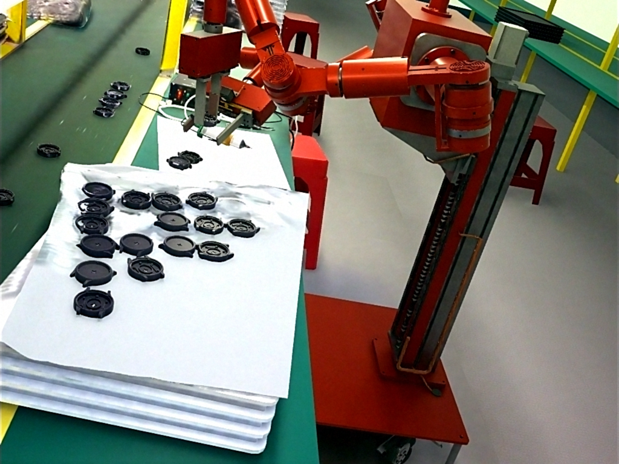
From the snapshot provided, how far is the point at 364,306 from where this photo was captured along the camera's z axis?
2.140 metres

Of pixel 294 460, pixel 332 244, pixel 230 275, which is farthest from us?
pixel 332 244

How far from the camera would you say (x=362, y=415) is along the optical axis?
1686 millimetres

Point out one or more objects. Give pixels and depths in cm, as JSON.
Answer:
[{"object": "watch case", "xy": [134, 197], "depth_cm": 112.9}]

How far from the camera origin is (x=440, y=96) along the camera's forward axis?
1211 millimetres

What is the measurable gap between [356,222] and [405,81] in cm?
216.7

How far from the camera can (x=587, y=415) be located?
2.348 metres

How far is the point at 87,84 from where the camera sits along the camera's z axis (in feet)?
6.330

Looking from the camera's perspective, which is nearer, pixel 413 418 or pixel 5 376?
pixel 5 376

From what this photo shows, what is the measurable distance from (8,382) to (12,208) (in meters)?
0.544

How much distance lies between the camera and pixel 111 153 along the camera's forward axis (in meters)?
1.559

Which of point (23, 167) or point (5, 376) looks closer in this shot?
point (5, 376)

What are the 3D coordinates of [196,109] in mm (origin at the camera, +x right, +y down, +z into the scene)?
(-227, -245, 1363)

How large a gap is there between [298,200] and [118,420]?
599 millimetres

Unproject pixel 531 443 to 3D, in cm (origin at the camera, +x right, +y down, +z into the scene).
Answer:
(70.1, 66.9, 214.6)

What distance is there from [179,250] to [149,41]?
171.5 cm

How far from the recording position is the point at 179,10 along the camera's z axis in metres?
2.063

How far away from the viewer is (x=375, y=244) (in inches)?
123.25
